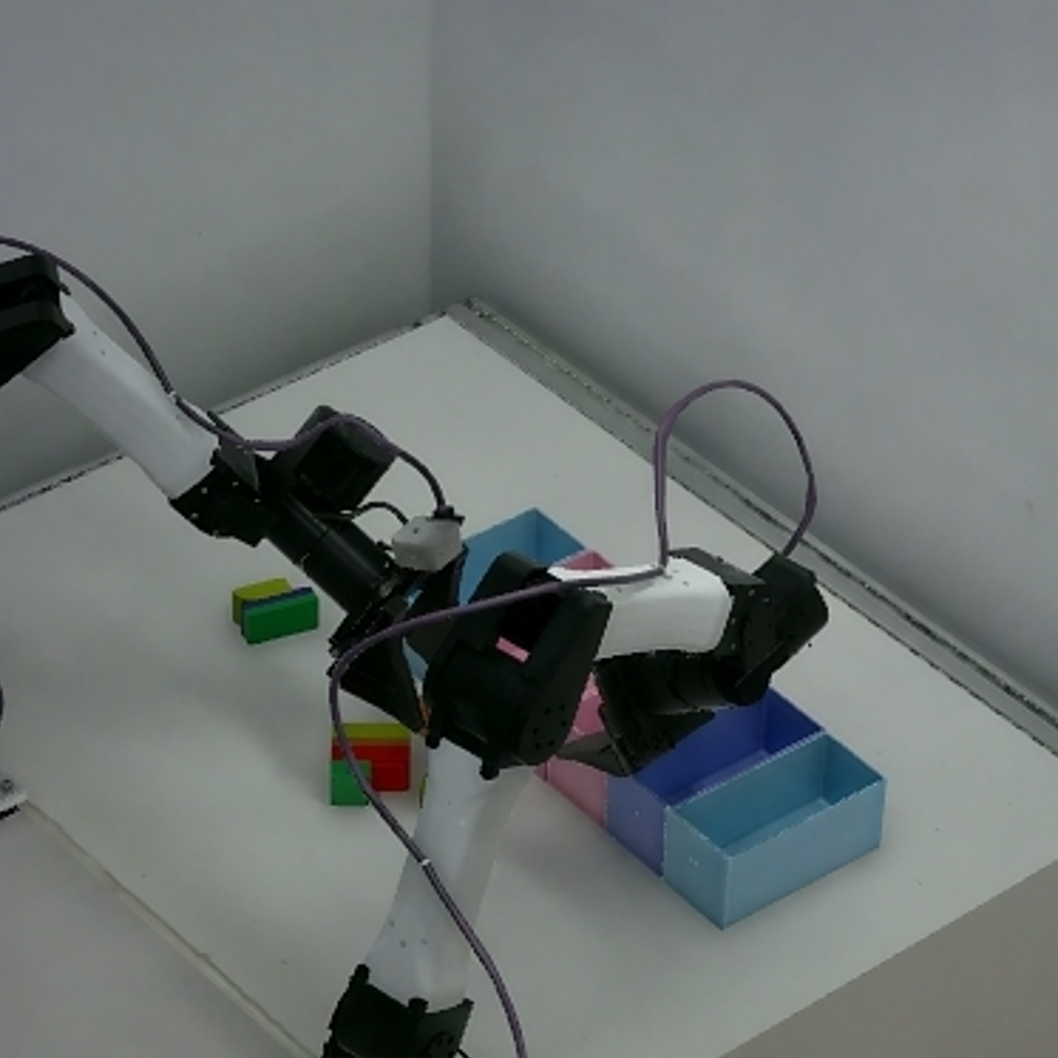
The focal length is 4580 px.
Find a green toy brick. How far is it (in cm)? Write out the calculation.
Position in the image: (290, 616)
Opposite edges: (244, 628), (320, 609)
Span in pixels = √((320 - 244)² + (628 - 609)²) = 78 px
Real span ≈ 6.8 cm
Depth = focal length · real span / span in pixels = 4580 · 6.8 / 78 = 399.3 cm
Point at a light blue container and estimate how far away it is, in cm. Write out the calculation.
Position in the image: (826, 821)
Opposite edges: (663, 884), (883, 774)
Span in pixels = √((883 - 663)² + (884 - 774)²) = 246 px
Real span ≈ 19.5 cm
Depth = focal length · real span / span in pixels = 4580 · 19.5 / 246 = 363.0 cm
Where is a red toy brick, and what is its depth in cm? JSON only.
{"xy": [381, 761], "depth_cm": 368.7}
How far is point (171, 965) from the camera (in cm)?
352.9
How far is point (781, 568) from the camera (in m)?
3.449
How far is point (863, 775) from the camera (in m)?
3.652
